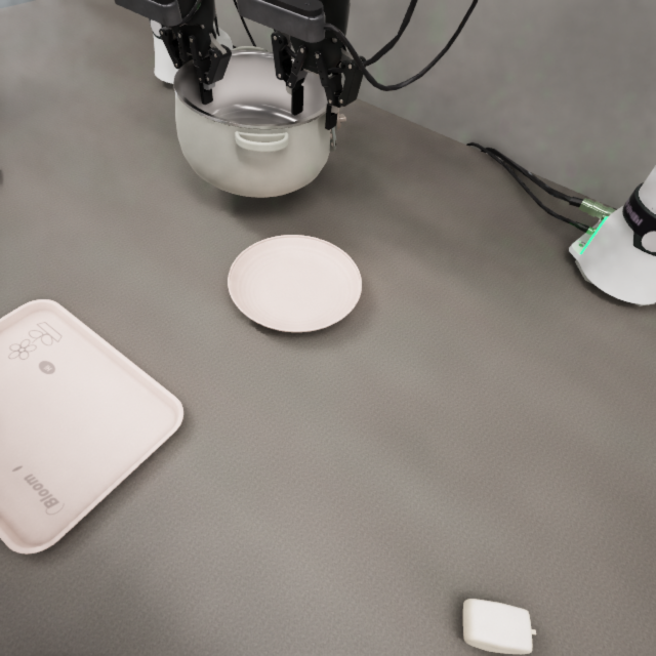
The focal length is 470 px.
The Euclidean distance from the small white block located at (507,632) to the pink plate located at (306,278) measures 0.516 metres.
The distance between the camera and the small white block located at (507,632) comes out to 0.430 metres.
The distance from the camera to the pink plate located at (306,278) is 0.740 metres.
